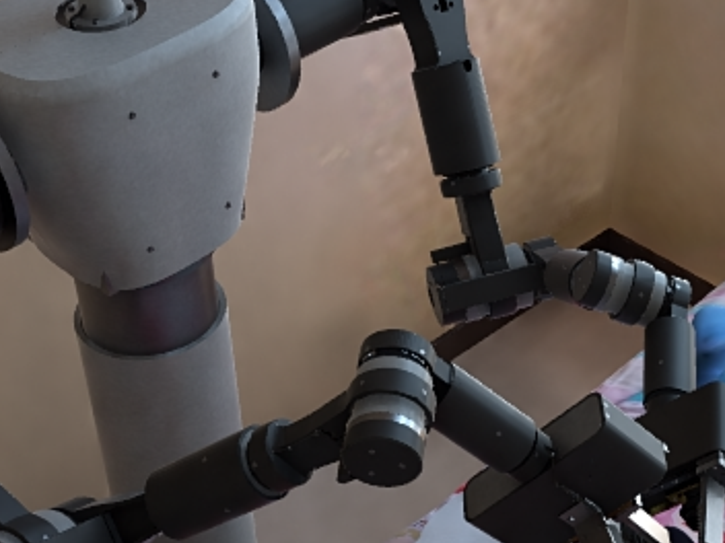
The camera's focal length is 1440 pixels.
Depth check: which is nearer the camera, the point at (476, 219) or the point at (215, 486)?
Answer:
the point at (215, 486)
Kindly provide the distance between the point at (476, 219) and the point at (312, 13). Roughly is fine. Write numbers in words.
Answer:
thirty-one centimetres
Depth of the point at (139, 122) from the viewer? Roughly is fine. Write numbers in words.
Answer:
one hundred forty-one centimetres
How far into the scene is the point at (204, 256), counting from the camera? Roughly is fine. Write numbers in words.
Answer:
one hundred fifty-nine centimetres
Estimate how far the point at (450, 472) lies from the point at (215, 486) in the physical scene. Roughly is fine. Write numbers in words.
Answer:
one hundred fifty-eight centimetres
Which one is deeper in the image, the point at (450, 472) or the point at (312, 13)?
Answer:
the point at (450, 472)
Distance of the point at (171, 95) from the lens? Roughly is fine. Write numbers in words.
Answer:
one hundred forty-three centimetres
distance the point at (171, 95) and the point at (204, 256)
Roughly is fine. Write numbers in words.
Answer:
twenty-three centimetres
